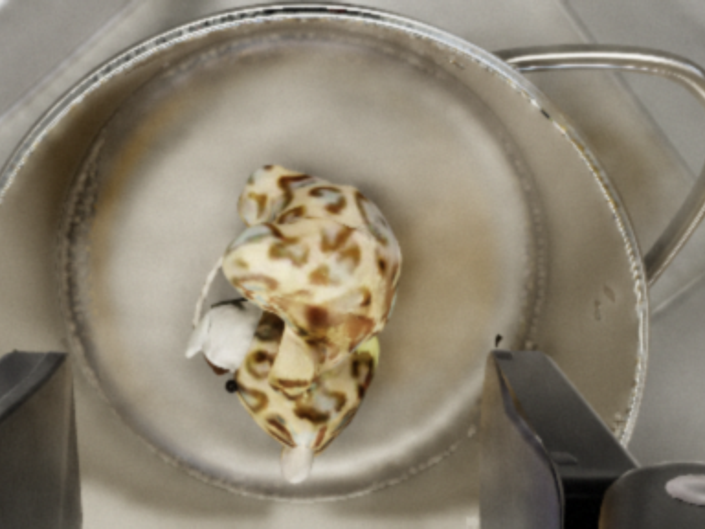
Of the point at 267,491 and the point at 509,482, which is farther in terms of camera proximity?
the point at 267,491

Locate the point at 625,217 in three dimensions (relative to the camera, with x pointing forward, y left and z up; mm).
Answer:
(191, -50, 9)

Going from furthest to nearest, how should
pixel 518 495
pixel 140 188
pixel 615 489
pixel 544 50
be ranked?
pixel 140 188 > pixel 544 50 > pixel 518 495 > pixel 615 489

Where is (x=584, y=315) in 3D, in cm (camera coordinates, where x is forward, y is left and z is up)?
(22.6, -5.0, -1.1)

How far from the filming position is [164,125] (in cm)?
24.2

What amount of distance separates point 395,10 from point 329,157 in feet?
0.12

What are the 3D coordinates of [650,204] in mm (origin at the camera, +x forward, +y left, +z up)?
(257, -73, 15)

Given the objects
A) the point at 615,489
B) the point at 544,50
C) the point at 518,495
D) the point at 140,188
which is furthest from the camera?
the point at 140,188

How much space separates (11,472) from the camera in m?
0.09

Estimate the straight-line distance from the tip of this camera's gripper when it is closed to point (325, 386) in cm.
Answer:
11.5

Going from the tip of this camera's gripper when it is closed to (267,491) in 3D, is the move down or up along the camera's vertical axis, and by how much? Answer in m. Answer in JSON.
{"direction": "down", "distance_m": 0.039}

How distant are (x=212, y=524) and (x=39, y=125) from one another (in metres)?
0.11

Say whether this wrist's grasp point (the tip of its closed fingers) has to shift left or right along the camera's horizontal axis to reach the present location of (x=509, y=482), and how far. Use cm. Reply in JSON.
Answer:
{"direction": "right", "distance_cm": 2.1}

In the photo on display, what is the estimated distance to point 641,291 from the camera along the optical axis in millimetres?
195

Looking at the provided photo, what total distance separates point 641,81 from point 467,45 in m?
0.07

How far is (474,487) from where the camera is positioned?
0.24 metres

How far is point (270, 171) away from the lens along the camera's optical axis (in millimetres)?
235

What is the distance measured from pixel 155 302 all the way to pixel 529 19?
0.366 feet

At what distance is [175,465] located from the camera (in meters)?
0.26

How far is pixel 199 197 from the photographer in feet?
0.81

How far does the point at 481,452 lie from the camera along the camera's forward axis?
106mm

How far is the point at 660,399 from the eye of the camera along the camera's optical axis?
241 mm

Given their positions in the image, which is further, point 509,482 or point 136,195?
point 136,195

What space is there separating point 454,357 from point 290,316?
2.64 inches

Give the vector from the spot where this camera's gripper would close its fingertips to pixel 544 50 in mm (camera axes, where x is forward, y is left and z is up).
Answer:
(80, -42, 57)

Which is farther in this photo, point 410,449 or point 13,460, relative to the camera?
point 410,449

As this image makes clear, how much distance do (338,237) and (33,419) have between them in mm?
122
